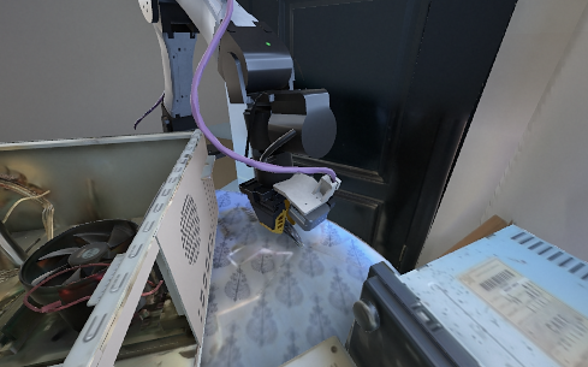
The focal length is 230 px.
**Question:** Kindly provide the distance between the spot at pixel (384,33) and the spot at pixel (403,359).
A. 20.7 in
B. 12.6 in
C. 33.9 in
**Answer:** C

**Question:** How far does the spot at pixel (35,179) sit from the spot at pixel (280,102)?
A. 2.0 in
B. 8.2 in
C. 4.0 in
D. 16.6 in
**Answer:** D

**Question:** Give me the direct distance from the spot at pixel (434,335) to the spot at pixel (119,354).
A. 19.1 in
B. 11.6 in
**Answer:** B

